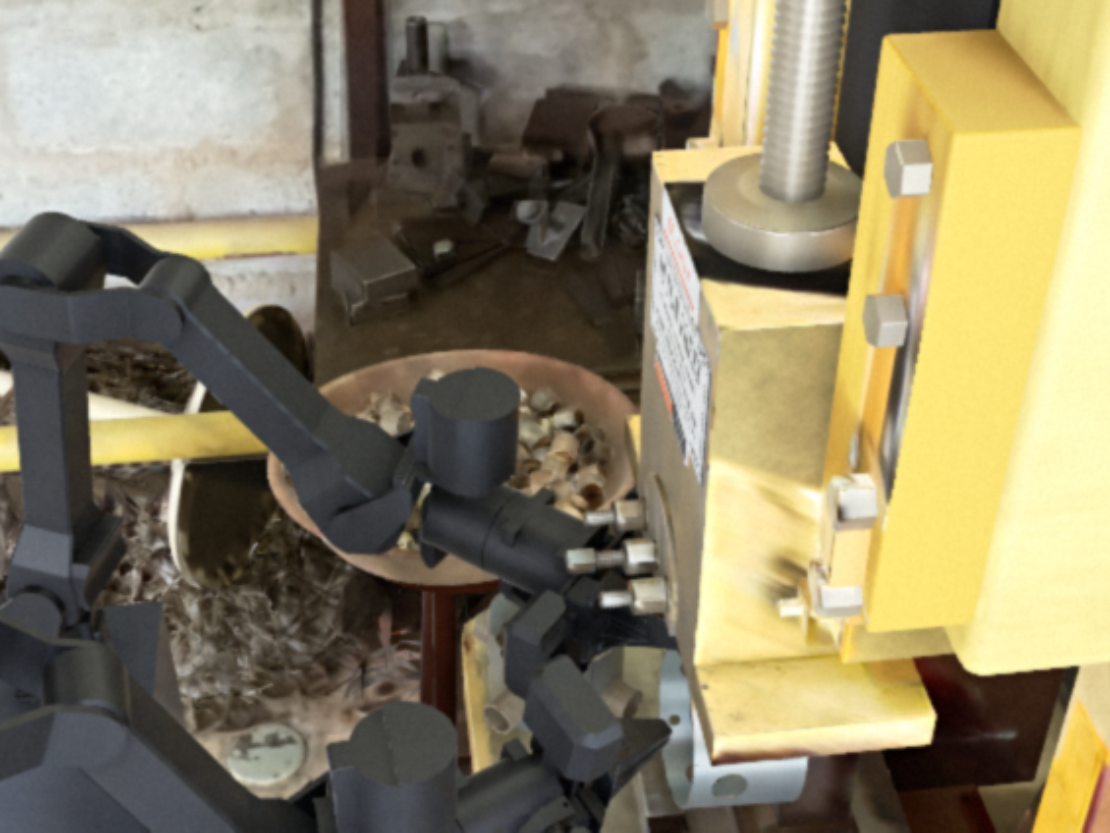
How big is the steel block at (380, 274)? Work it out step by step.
Actual span ≈ 10.3 cm
Edge pixels: (338, 291), (412, 262)
Apparent span = sqrt((412 - 338)^2 + (291 - 262)^2) = 79 px
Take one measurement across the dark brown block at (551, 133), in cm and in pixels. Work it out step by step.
Actual span ≈ 8.9 cm
Edge pixels: (524, 128), (587, 141)
Apparent span = sqrt((587 - 524)^2 + (141 - 128)^2) = 64 px
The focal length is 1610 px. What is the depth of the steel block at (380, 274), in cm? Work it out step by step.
Depth = focal length * actual span / apparent span = 1610 * 10.3 / 79 = 209.9 cm
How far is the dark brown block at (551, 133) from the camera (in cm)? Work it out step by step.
Depth = focal length * actual span / apparent span = 1610 * 8.9 / 64 = 223.9 cm
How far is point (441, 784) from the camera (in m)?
0.829
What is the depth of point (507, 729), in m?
1.177
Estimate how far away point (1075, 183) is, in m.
0.611
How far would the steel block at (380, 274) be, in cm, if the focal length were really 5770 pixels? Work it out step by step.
Depth = focal length * actual span / apparent span = 5770 * 10.3 / 79 = 752.3 cm
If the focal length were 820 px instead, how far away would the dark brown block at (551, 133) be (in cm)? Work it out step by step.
Depth = focal length * actual span / apparent span = 820 * 8.9 / 64 = 114.0 cm
